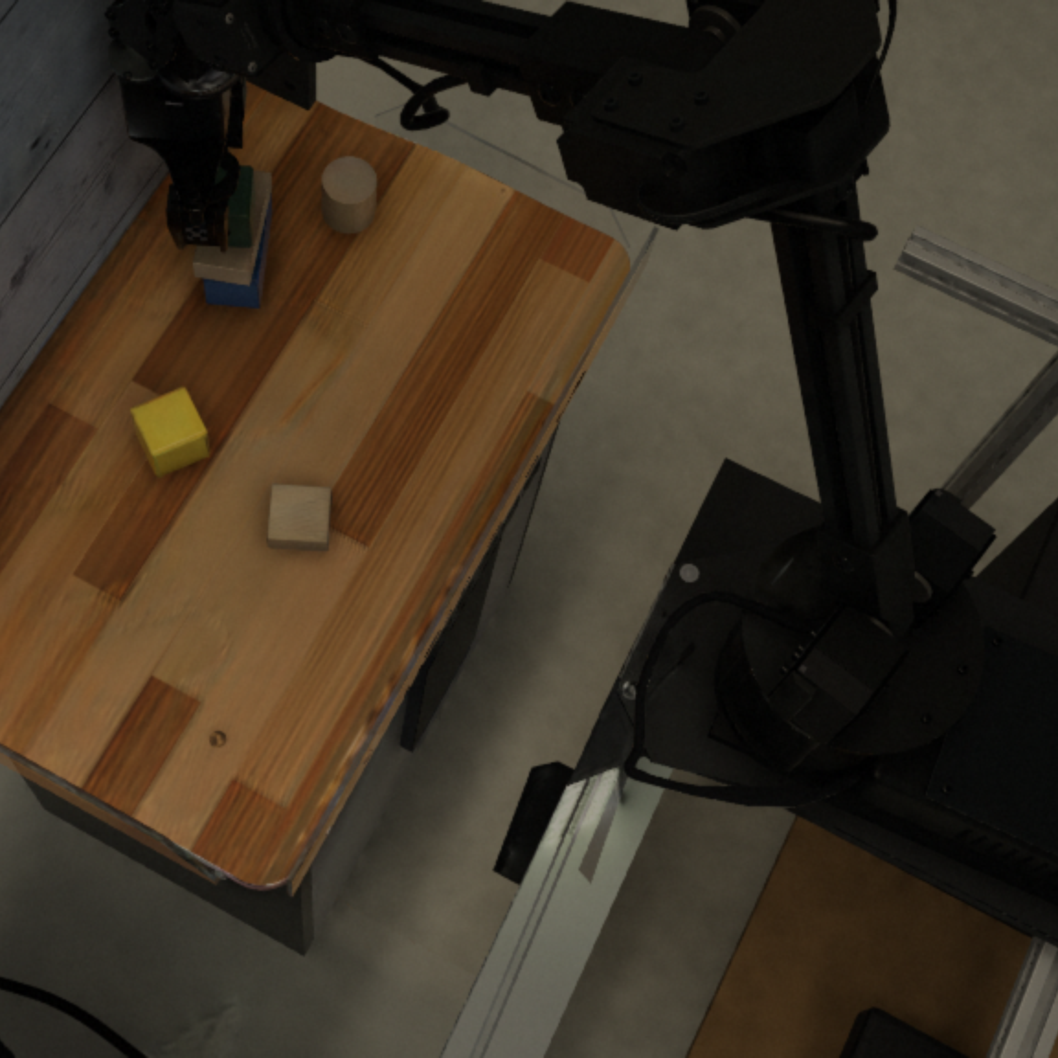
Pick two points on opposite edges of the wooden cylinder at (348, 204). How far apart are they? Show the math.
True size: about 4.1 cm
Endpoints: (348, 156), (348, 233)
Size in pixels = 233 - 156 = 77 px
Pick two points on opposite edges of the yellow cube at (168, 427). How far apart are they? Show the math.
True size: about 3.9 cm
Endpoints: (156, 396), (185, 466)
Size in pixels = sqrt((185 - 156)^2 + (466 - 396)^2) = 76 px
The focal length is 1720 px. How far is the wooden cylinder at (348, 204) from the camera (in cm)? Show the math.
Depth = focal length * true size / size in pixels = 1720 * 4.1 / 77 = 91.6 cm
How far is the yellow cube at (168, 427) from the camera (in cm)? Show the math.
Depth = focal length * true size / size in pixels = 1720 * 3.9 / 76 = 88.3 cm
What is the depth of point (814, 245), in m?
0.530
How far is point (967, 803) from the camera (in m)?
0.738
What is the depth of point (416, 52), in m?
0.610
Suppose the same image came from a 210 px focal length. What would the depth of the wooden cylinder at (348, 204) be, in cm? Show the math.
Depth = focal length * true size / size in pixels = 210 * 4.1 / 77 = 11.2 cm
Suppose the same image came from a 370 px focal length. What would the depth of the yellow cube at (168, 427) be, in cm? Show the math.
Depth = focal length * true size / size in pixels = 370 * 3.9 / 76 = 19.0 cm
